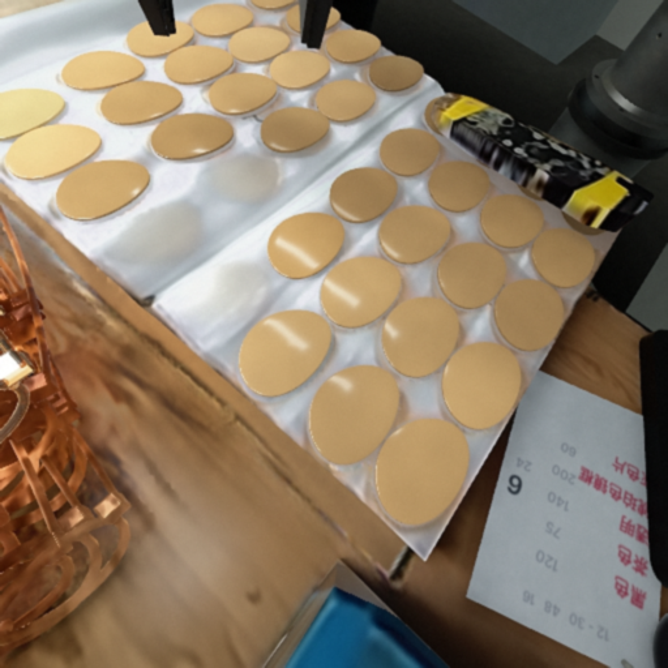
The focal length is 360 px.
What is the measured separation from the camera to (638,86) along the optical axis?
40.0 centimetres

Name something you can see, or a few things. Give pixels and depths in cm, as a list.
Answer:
- white sheet [187,272]: 18.9 cm
- tan lens [308,247]: 19.4 cm

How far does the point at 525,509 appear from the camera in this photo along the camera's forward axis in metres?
0.204

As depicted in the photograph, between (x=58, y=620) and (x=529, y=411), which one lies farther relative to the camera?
(x=529, y=411)

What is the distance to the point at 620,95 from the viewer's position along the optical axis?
41.6 cm

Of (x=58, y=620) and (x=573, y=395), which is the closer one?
(x=58, y=620)

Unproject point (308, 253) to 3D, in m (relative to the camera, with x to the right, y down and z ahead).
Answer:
(-0.014, -0.043, 0.193)

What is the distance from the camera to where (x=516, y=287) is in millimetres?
202

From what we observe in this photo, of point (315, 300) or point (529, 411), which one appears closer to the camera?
point (315, 300)

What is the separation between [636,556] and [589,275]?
16.2cm

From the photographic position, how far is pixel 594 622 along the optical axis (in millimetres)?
185

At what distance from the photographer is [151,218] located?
0.637ft

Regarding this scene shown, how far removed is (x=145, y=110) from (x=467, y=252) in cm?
21.5

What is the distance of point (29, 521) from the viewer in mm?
158

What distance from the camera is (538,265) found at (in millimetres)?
212

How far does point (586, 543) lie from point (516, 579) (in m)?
0.049

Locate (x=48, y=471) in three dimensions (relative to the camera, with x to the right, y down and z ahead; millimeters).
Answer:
(-122, 59, 153)

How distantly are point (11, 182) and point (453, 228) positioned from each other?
9.79 inches
